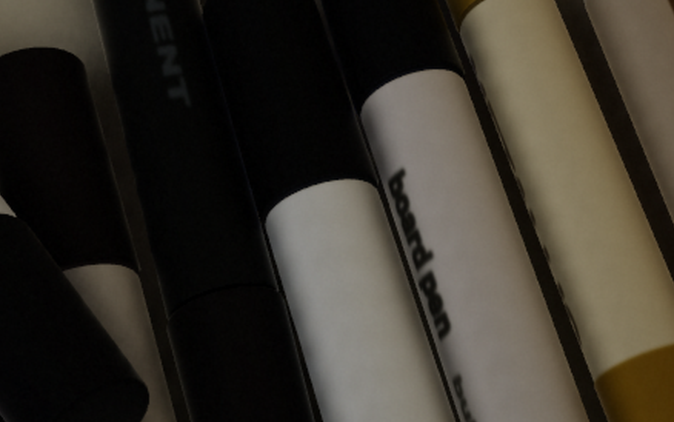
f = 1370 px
In this image, the depth of the surface at (196, 3) is roughly 0.20 meters.
Measured from the camera, the surface at (59, 358) is 0.15 meters away.
The black capped white marker seen at (451, 231) is at a depth of 0.17 meters.
